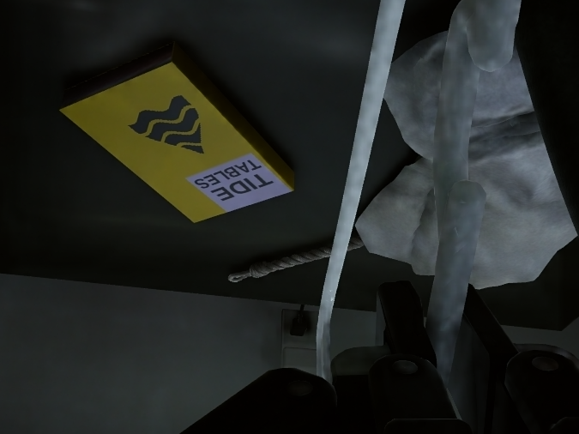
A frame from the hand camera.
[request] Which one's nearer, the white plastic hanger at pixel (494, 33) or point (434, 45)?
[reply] The white plastic hanger at pixel (494, 33).
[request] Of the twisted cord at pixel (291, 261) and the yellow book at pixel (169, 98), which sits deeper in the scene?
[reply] The twisted cord.
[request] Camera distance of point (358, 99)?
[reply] About 22.2 inches.
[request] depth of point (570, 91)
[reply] About 11.1 inches.
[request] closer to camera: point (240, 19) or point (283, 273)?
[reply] Point (240, 19).
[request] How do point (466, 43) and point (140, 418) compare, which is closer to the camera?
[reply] Point (466, 43).
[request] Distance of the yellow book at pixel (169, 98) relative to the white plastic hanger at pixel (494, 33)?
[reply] About 17.5 inches.
